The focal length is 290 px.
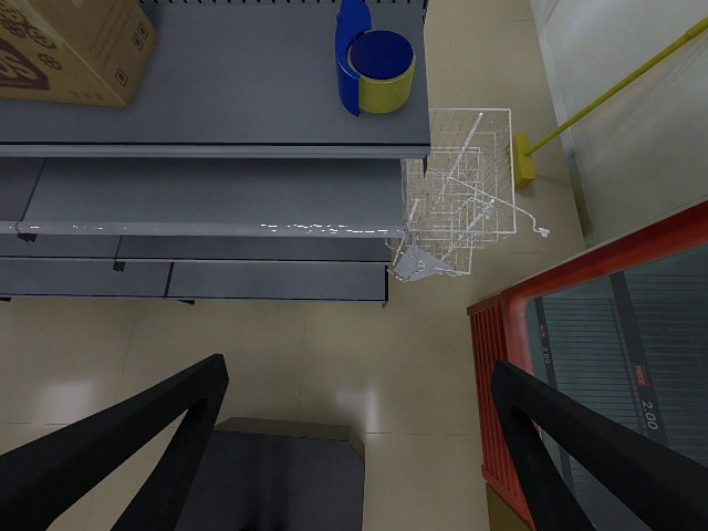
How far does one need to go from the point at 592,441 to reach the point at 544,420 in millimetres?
15

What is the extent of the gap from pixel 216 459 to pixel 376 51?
3.904 feet

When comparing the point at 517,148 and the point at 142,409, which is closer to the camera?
the point at 142,409

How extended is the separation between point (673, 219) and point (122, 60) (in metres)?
0.839

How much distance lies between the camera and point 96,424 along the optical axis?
62 mm

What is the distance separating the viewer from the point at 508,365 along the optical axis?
96mm

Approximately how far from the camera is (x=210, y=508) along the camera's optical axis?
2.995ft

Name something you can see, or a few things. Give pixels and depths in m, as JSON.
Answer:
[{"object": "white wire basket", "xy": [485, 210], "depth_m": 0.727}, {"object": "blue tape dispenser", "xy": [383, 61], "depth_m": 0.356}, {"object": "yellow handled broom", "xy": [520, 164], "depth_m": 1.415}]

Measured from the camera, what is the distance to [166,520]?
0.257 ft

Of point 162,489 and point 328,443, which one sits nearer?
point 162,489

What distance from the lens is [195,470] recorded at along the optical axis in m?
0.090

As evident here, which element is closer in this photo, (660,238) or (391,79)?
(391,79)

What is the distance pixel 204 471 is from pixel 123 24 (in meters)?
1.158

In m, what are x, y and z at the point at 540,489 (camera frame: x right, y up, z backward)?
(0.052, -0.062, -0.079)

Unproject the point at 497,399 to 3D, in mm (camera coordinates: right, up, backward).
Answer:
(51, -48, -101)

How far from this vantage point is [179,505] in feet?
0.274

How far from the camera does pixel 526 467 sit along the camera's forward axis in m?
0.084

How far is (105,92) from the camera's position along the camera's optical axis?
392 mm
